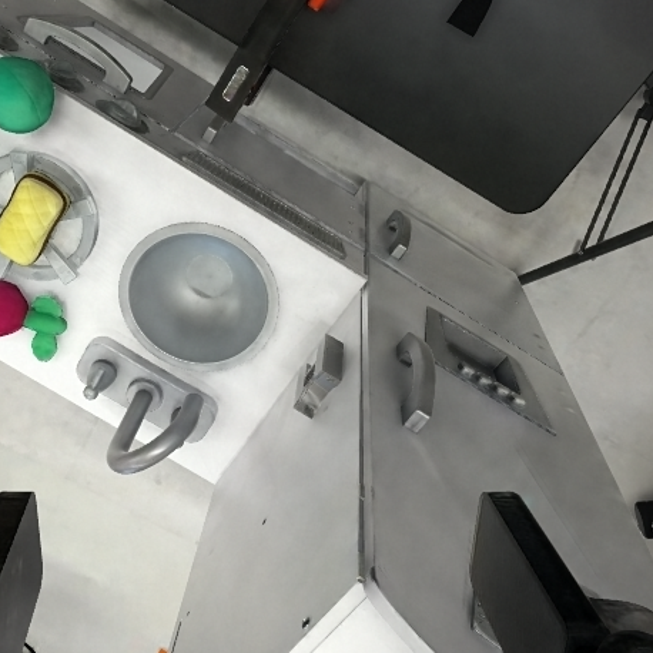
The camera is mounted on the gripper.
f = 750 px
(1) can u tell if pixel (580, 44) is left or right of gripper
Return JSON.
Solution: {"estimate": "right"}
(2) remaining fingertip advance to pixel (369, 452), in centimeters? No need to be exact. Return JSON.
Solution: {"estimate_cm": 28}
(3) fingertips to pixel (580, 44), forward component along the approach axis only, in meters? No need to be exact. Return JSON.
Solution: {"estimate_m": 0.27}
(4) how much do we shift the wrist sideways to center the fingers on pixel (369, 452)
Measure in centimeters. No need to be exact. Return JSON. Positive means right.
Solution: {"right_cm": 9}
